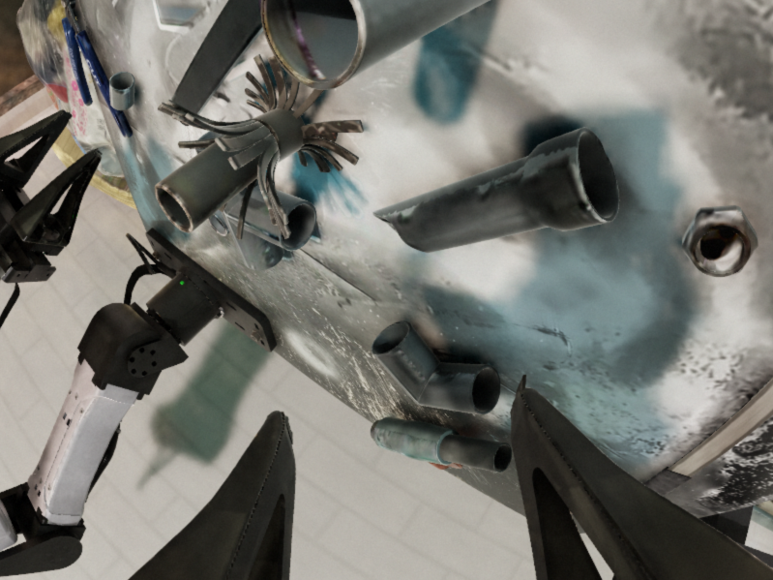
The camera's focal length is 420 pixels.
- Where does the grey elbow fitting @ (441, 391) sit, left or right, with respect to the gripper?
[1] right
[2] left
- [1]
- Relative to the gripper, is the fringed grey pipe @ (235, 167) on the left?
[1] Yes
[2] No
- [1]
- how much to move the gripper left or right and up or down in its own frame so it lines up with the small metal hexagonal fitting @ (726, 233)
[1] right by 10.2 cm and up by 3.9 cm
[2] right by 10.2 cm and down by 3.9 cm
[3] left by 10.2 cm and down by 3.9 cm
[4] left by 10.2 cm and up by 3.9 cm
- [1]
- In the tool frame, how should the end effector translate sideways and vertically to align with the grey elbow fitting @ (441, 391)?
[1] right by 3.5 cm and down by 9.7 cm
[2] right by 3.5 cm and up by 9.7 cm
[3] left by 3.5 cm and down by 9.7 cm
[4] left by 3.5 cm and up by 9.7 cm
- [1]
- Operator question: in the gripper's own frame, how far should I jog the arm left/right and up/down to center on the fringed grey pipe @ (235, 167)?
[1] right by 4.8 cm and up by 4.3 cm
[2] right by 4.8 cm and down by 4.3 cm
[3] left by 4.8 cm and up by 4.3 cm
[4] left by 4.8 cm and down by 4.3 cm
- [3]
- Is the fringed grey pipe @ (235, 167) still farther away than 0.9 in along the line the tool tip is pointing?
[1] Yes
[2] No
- [1]
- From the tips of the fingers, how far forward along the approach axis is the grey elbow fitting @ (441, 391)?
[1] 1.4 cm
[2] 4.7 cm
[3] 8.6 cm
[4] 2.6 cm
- [3]
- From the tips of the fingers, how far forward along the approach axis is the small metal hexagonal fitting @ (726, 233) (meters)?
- 0.021 m
